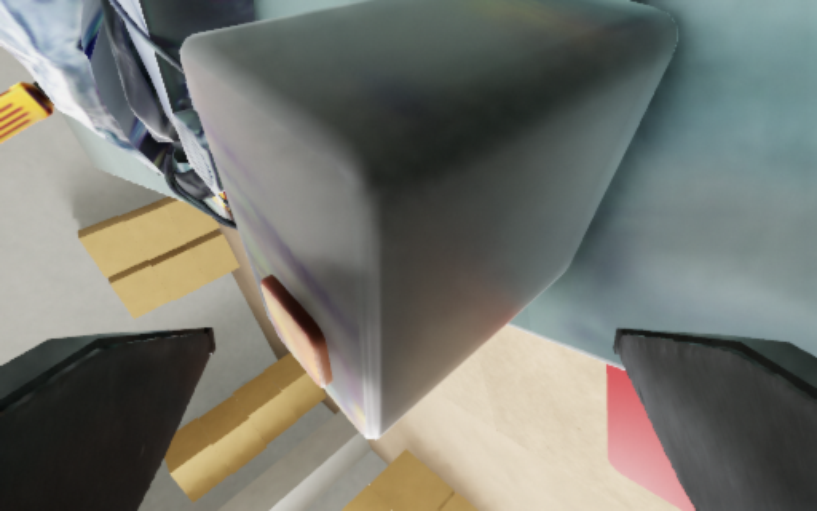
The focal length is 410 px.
**Question:** Looking at this frame, how far are the fingertips from pixel column 670, row 205?
**Answer:** About 82 millimetres straight-line.

**Question:** Looking at this frame, how far are the fingertips from pixel column 742, row 203?
**Answer:** About 87 millimetres straight-line.

**Question:** Looking at this frame, how far are the fingertips from pixel column 187, row 133?
**Answer:** About 202 millimetres straight-line.

